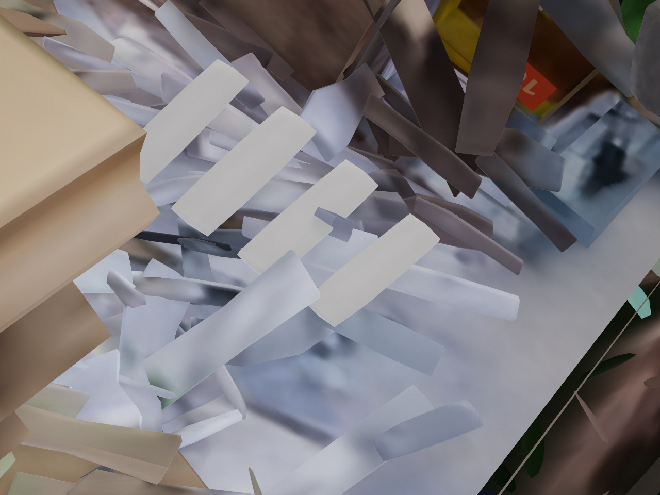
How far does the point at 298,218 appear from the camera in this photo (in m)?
0.718

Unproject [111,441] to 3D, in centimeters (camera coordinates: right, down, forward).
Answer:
(-6.7, 5.9, 60.7)

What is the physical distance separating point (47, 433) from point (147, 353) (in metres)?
0.066

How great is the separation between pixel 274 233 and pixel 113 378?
0.315 feet

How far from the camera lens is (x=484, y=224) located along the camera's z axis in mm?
799

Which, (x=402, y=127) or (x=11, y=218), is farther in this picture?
(x=402, y=127)

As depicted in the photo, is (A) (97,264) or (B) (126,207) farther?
(A) (97,264)

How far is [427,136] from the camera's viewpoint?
0.794 m

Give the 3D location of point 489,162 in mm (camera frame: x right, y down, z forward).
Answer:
(64, -34, 801)

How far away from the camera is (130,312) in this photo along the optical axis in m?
0.671

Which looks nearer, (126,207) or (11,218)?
(11,218)

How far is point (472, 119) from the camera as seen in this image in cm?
73.2

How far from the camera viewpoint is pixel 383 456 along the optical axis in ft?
2.203

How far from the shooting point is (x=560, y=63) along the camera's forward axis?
88.2 cm

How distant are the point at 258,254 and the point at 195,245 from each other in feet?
0.081

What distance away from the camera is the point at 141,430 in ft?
1.994

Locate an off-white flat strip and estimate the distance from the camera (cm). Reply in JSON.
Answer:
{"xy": [167, 141], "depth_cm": 71.7}

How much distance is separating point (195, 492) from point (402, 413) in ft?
0.323
